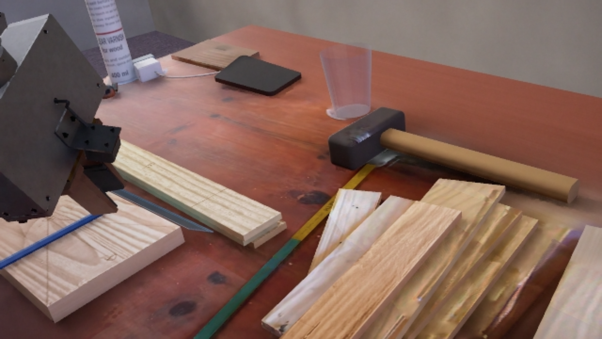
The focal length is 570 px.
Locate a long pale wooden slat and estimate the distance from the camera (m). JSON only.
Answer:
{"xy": [245, 211], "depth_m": 0.573}

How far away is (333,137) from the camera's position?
2.160ft

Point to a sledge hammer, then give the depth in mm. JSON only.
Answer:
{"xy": [357, 150], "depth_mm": 649}

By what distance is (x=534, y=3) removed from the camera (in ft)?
6.839

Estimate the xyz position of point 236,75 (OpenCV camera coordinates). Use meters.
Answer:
(-0.115, -0.166, 1.012)

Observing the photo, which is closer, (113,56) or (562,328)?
(562,328)

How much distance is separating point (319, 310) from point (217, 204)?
0.213 metres

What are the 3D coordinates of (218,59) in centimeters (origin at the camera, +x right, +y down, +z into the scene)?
(-16.5, -22.0, 114.3)

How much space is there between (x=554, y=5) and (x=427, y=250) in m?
1.870

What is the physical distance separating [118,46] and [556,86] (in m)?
1.673

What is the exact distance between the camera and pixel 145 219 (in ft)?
1.949

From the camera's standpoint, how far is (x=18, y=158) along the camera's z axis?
40.8cm

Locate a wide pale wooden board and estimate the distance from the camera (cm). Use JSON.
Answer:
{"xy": [118, 248], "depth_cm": 55.3}

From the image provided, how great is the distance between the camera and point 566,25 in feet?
6.606

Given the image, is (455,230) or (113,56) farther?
(113,56)

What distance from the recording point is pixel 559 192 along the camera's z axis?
21.02 inches

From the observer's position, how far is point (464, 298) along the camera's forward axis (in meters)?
0.436

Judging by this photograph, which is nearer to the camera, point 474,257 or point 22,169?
point 22,169

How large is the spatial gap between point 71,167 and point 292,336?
0.734 ft

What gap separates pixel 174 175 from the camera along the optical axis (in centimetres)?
67.2

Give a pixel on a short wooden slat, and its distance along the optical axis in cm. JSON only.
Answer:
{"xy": [395, 247], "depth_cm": 47.2}
